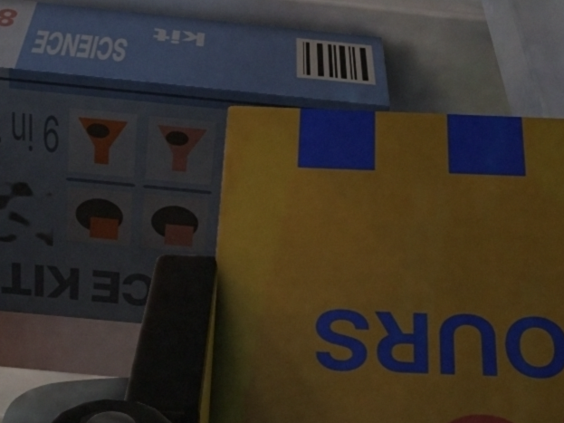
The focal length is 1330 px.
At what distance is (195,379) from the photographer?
0.127 metres

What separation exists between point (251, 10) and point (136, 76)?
0.077 m

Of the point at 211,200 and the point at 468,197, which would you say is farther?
the point at 211,200

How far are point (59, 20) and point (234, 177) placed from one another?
453 millimetres

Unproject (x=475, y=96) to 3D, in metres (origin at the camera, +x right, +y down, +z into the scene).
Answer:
(0.092, -0.055, 0.637)

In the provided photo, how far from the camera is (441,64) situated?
0.628 meters

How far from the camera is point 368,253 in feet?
0.507

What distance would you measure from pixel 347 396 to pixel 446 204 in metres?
0.029

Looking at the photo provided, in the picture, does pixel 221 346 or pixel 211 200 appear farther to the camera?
pixel 211 200

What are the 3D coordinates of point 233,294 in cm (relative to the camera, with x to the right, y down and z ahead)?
(-0.6, 0.9, 15.0)

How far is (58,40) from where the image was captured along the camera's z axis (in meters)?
0.581

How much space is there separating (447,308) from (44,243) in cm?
47.5

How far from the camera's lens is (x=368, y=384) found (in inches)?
5.70

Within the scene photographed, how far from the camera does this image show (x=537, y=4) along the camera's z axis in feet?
1.845

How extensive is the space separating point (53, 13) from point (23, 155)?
6.8cm

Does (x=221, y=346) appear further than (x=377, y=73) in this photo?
No

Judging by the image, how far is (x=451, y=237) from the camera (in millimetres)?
156

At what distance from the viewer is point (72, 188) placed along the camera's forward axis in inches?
23.26

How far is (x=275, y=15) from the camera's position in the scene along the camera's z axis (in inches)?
24.15

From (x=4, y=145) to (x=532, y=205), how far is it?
1.463ft

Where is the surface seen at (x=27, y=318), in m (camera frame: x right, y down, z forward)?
(-0.137, 0.058, 0.716)
